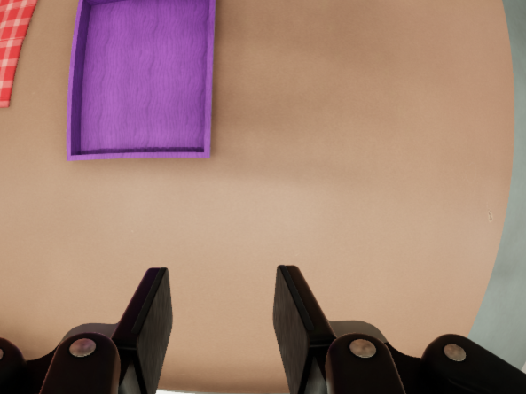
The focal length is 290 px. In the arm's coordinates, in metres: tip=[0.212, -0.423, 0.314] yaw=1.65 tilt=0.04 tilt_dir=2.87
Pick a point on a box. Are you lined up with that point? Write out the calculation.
Box: at (156, 81)
Spot straight below the gripper: (219, 181)
Offset right in the image ≈ -0.096 m
Offset up in the image ≈ 0.158 m
Image right, in the arm's axes = (cos(yaw), sin(yaw)) = (cos(1.65), sin(1.65)) = (-0.079, 0.997)
Image up, in the arm's axes = (-sin(yaw), cos(yaw)) = (-0.997, -0.079)
Move = offset right × image right + offset up × image up = -0.096 × (-0.079, 0.997) + 0.158 × (-0.997, -0.079) = (-0.150, -0.108) m
New position = tip + move = (0.212, -0.423) + (-0.150, -0.108) = (0.062, -0.531) m
Distance to move = √((-0.150)² + (-0.108)²) = 0.185 m
Lined up (within 0.02 m)? 0.185 ≥ 0.02, so no
